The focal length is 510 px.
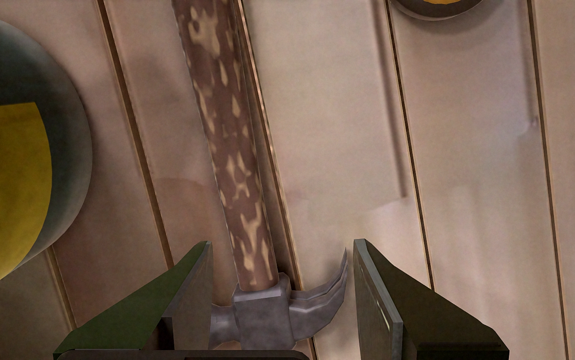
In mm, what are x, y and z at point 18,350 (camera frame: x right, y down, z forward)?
(-189, 120, 355)

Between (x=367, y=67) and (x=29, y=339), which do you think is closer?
(x=367, y=67)

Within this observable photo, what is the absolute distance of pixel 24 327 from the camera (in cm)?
35.0

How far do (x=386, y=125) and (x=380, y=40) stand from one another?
50mm

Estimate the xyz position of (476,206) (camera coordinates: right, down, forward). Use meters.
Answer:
(0.117, 0.016, 0.312)

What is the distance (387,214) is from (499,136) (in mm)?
81

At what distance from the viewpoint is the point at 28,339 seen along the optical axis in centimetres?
35.2

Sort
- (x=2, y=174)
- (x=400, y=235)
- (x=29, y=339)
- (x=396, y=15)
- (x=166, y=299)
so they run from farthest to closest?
(x=29, y=339) > (x=400, y=235) > (x=396, y=15) > (x=2, y=174) > (x=166, y=299)

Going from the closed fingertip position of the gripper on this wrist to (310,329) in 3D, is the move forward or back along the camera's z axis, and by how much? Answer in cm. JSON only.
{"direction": "forward", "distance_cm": 10.4}

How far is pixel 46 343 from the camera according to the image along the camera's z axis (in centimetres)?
35.2

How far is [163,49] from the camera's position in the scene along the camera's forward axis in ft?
0.998

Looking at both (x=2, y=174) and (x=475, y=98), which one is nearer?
(x=2, y=174)

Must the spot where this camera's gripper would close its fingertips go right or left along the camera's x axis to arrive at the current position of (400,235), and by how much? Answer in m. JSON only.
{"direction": "right", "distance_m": 0.072}

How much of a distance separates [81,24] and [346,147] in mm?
177

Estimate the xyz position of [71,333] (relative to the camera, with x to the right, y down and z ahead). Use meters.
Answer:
(-0.055, 0.039, 0.129)

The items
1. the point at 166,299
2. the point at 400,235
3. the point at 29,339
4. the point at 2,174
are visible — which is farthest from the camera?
the point at 29,339

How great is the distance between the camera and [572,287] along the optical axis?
318 mm

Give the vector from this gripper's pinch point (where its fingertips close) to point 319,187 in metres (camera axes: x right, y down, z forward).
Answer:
(0.021, -0.031, 0.116)

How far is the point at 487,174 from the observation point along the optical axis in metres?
0.307

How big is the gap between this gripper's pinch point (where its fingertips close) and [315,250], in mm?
127

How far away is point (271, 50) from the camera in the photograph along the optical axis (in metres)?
0.300

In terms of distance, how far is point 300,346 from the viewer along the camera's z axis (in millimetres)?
340

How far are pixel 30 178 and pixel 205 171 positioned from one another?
0.336ft

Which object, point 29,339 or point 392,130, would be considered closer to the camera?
point 392,130

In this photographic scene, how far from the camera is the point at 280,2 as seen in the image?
0.965 ft

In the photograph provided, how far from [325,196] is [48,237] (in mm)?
168

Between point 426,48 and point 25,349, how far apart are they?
0.334 m
